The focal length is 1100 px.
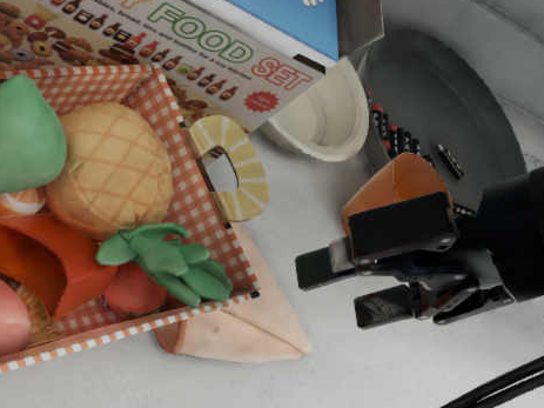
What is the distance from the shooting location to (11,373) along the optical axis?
28.28 inches

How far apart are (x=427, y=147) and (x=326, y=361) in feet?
1.063

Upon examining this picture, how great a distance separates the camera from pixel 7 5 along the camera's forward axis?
0.739 m

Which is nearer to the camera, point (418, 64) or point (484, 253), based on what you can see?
point (484, 253)

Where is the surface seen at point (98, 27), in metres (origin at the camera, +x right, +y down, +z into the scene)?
(-0.118, -0.120, 0.758)

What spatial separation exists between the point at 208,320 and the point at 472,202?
0.423 m

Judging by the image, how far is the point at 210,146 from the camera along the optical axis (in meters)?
0.778

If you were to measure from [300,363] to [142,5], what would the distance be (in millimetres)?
323

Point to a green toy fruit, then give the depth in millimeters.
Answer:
(17, 120), 664 millimeters

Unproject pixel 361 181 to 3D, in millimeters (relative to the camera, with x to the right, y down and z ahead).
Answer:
(86, -21, 1057)

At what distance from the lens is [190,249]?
720 mm

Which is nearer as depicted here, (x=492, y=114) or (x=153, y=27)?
(x=153, y=27)

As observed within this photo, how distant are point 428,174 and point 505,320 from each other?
21.0 cm

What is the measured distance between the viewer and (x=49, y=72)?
71.4 cm

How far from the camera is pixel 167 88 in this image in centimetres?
78.2

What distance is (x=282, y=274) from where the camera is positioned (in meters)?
0.927

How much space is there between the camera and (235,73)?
0.801 metres

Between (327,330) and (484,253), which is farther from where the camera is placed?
(327,330)
